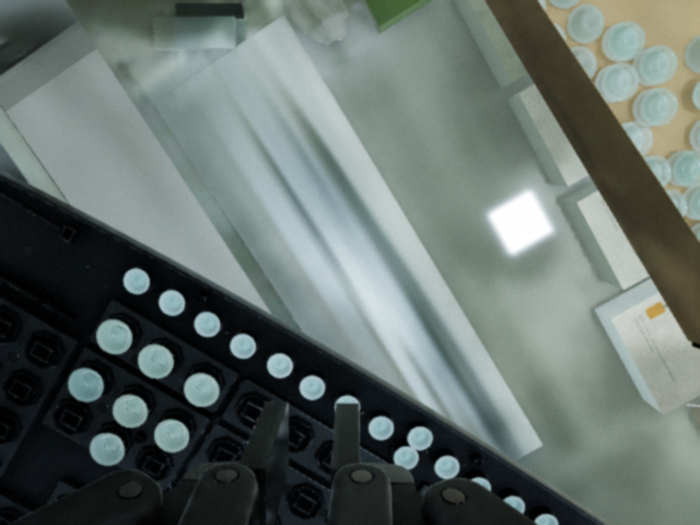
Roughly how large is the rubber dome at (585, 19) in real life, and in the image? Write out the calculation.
Physical size ≈ 1.4 cm
Opposite edges: (585, 4), (585, 43)
Size in pixels = 43 − 4 = 39 px
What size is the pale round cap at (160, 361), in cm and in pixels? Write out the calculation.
Physical size ≈ 1.4 cm
Opposite edges: (137, 361), (173, 361)
Size in pixels = 173 − 137 = 36 px
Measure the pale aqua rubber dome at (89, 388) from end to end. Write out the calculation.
Physical size ≈ 1.3 cm
Opposite edges: (73, 372), (98, 397)
Size in pixels = √((98 − 73)² + (397 − 372)²) = 35 px
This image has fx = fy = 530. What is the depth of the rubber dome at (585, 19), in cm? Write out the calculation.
Distance = focal length × physical size ÷ size in pixels = 530 × 1.4 ÷ 39 = 19.0 cm
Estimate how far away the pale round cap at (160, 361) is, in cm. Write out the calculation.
Distance = focal length × physical size ÷ size in pixels = 530 × 1.4 ÷ 36 = 20.6 cm
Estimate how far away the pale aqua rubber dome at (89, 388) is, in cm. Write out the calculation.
Distance = focal length × physical size ÷ size in pixels = 530 × 1.3 ÷ 35 = 19.7 cm
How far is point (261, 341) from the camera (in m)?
0.209
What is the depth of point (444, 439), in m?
0.214
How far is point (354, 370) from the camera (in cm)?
20.5
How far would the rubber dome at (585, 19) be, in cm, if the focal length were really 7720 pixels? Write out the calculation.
Distance = focal length × physical size ÷ size in pixels = 7720 × 1.4 ÷ 39 = 277.1 cm
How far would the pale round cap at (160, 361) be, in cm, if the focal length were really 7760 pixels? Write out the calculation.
Distance = focal length × physical size ÷ size in pixels = 7760 × 1.4 ÷ 36 = 301.8 cm
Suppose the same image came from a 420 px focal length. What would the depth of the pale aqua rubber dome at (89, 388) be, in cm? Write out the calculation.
Distance = focal length × physical size ÷ size in pixels = 420 × 1.3 ÷ 35 = 15.6 cm
